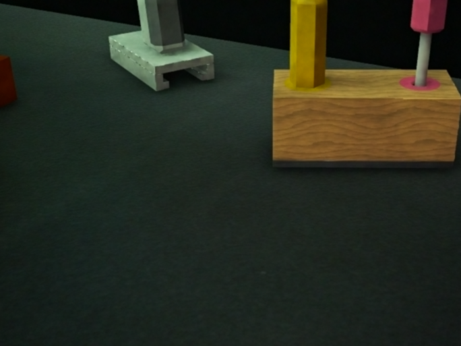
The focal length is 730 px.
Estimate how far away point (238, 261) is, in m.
0.38
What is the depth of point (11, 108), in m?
0.57
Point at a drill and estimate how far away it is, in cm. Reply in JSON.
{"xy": [133, 52], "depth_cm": 61.8}
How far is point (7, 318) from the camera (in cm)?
34.4
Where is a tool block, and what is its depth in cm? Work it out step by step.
Location: (322, 137)
Edges: (273, 117), (459, 119)
Size in pixels = √((459 - 273)² + (119 - 117)²) = 186 px
Actual size ≈ 11.6 cm
Distance from the camera = focal length × actual size / size in pixels = 730 × 11.6 / 186 = 45.5 cm
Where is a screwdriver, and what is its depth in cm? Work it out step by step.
Location: (314, 40)
Edges: (290, 43), (326, 44)
Size in pixels = √((326 - 290)² + (44 - 43)²) = 36 px
Actual size ≈ 2.2 cm
Distance from the camera = focal length × actual size / size in pixels = 730 × 2.2 / 36 = 44.6 cm
